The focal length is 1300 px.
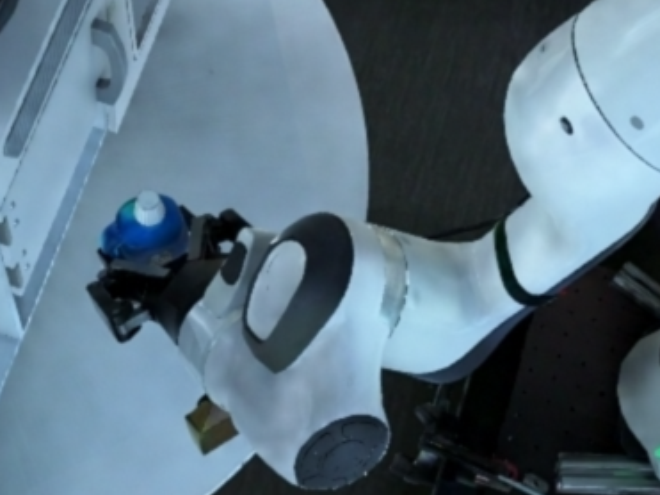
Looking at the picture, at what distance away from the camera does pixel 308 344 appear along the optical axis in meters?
0.844

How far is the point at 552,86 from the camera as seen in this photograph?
0.700 m

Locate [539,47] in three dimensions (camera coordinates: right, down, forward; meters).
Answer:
(0.116, -0.110, 0.724)

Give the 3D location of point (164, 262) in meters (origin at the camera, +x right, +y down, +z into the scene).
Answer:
(-0.142, 0.013, 1.114)

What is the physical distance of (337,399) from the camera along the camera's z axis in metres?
0.835

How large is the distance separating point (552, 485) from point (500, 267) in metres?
0.461

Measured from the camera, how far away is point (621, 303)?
4.457 ft

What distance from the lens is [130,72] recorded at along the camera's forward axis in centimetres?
136.4

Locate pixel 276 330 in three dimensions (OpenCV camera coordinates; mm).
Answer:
(-35, 54, 847)

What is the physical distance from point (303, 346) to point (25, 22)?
346 millimetres

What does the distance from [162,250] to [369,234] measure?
0.918 ft

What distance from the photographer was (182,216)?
43.74 inches

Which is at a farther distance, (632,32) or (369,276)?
(369,276)

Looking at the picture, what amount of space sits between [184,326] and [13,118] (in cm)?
19.9

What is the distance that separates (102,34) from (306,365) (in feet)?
1.408

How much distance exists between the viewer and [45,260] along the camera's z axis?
131.0 cm

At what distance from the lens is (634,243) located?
1404mm

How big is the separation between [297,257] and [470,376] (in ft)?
1.683

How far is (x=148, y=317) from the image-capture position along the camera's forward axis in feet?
3.377
